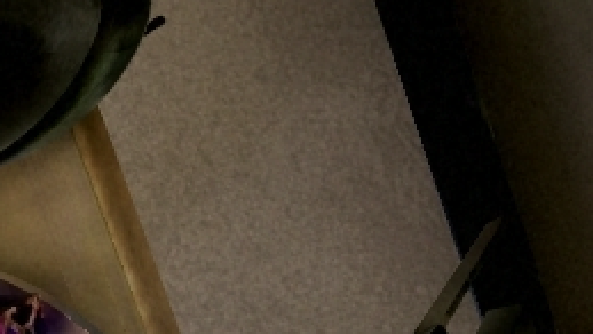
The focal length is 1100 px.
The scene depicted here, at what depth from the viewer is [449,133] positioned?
123.5 cm

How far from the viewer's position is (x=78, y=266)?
1.293 feet

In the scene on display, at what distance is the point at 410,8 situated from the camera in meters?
1.22

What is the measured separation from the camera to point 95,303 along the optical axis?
395mm

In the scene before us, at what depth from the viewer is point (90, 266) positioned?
0.39m

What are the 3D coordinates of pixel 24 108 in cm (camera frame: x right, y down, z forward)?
(-8.4, -1.8, 33.7)

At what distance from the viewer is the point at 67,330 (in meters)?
0.39

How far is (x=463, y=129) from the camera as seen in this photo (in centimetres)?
122.9

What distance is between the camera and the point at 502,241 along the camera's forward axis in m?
1.24

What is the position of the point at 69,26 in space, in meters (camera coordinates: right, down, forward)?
(-0.067, -0.042, 0.326)

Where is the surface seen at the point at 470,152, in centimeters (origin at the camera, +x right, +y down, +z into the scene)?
(19.3, -1.6, 123.1)

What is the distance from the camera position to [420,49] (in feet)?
4.02
